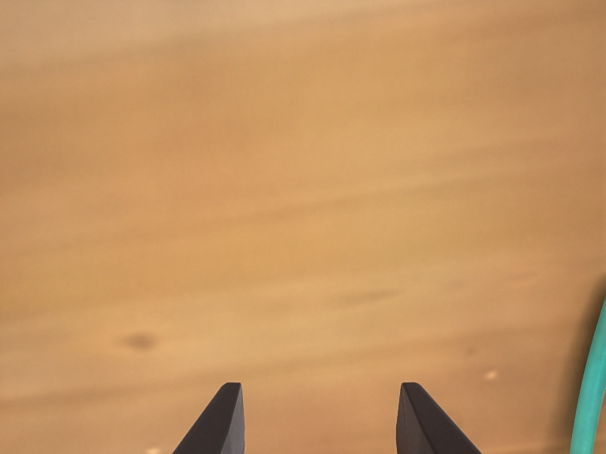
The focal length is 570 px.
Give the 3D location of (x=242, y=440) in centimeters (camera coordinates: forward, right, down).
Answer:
(10.2, -1.1, 3.8)

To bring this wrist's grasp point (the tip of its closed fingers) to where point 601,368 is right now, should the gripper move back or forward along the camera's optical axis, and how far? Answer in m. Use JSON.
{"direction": "forward", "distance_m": 0.053}

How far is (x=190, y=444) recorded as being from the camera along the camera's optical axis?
7.8 centimetres

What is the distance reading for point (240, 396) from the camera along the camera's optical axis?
0.322ft

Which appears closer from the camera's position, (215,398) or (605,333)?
(215,398)

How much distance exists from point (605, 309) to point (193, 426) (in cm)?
11.9

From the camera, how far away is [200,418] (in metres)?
0.09

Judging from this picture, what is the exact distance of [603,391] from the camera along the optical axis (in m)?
0.16

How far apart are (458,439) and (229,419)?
3.3 centimetres

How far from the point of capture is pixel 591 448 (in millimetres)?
171

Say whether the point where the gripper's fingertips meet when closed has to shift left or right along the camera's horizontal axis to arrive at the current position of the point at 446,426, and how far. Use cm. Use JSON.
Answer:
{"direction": "right", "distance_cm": 1.8}

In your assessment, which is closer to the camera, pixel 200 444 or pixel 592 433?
pixel 200 444

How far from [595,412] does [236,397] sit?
122 mm

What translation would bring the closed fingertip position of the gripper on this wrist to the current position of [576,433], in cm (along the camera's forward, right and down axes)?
(6.6, 7.9, 2.9)

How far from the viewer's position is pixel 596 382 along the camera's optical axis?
160mm

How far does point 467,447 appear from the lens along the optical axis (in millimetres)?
78

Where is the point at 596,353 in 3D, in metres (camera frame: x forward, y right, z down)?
(0.157, 0.081, 0.035)

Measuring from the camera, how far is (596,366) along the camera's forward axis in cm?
15.8

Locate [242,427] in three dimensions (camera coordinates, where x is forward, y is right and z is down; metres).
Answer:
(0.102, -0.011, 0.036)

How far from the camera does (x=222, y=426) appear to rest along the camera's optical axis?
0.273 ft

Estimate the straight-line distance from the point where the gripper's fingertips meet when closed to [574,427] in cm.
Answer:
10.7

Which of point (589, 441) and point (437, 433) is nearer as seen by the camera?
point (437, 433)
